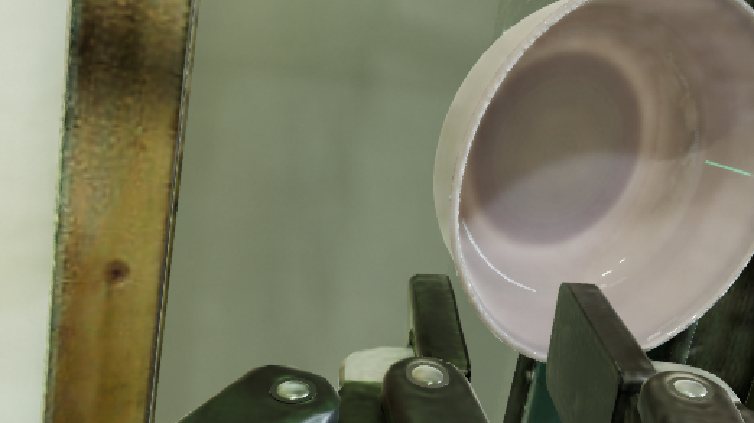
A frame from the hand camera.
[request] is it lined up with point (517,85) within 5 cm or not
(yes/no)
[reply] yes
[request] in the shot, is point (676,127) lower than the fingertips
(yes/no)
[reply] no
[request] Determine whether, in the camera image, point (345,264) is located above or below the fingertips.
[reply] above
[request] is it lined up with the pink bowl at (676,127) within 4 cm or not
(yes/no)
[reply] no
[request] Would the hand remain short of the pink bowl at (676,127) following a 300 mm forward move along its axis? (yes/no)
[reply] no
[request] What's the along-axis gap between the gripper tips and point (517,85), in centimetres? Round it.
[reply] 12 cm
